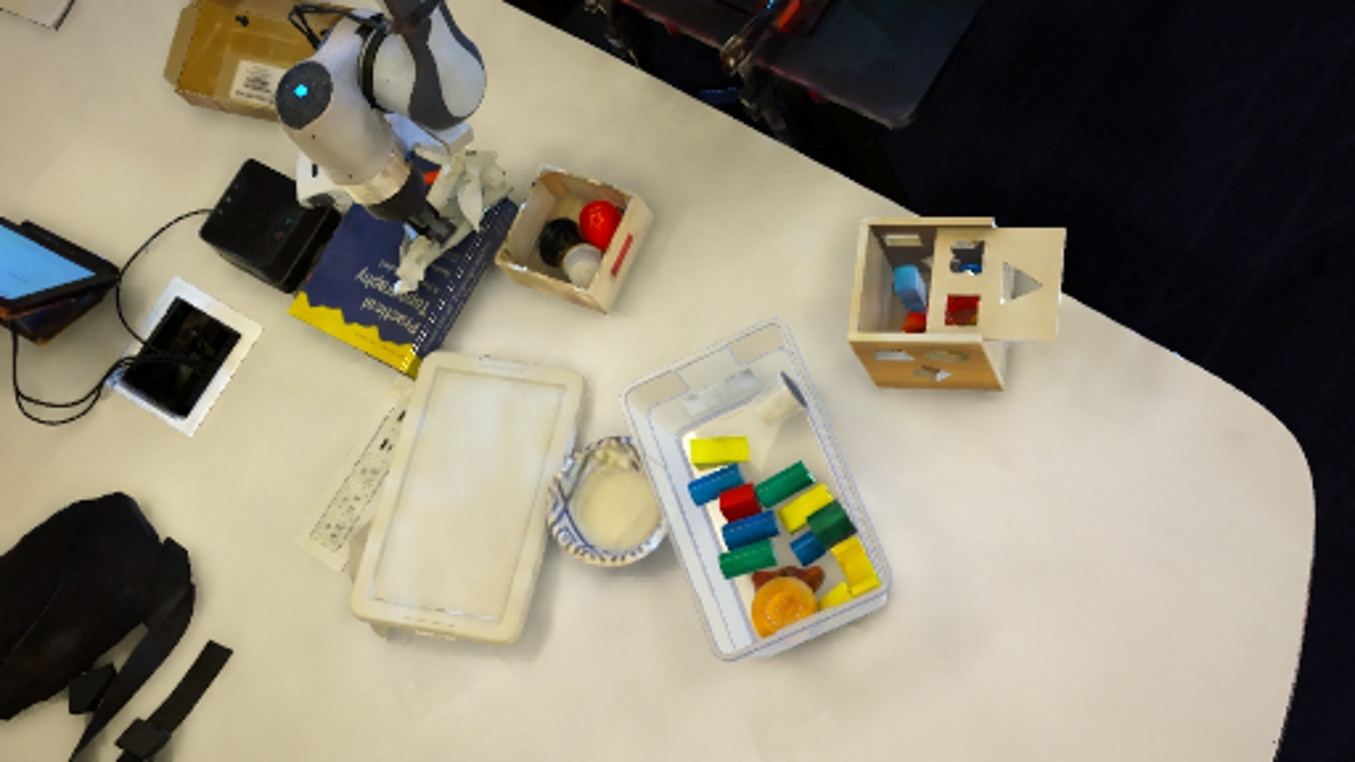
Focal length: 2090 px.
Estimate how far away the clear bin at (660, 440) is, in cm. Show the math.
Physical size ~ 20.0 cm
Edges: (667, 530), (843, 456)
Size in the image = sqrt((843 - 667)**2 + (530 - 456)**2) = 191 px
Depth = focal length * physical size / size in the image = 2090 * 20.0 / 191 = 218.8 cm
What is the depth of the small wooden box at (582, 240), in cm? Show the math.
Physical size ~ 14.6 cm
Edges: (519, 211), (631, 264)
Size in the image = sqrt((631 - 519)**2 + (264 - 211)**2) = 124 px
Depth = focal length * physical size / size in the image = 2090 * 14.6 / 124 = 246.1 cm
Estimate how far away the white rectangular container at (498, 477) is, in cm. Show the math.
Physical size ~ 33.8 cm
Edges: (429, 637), (505, 357)
Size in the image = sqrt((505 - 429)**2 + (637 - 357)**2) = 290 px
Depth = focal length * physical size / size in the image = 2090 * 33.8 / 290 = 243.6 cm
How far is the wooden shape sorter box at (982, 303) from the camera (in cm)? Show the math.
Physical size ~ 21.1 cm
Edges: (852, 300), (1057, 306)
Size in the image = sqrt((1057 - 852)**2 + (306 - 300)**2) = 205 px
Depth = focal length * physical size / size in the image = 2090 * 21.1 / 205 = 215.1 cm
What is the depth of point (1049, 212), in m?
3.110
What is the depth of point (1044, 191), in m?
3.124
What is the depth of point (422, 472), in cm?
237.0
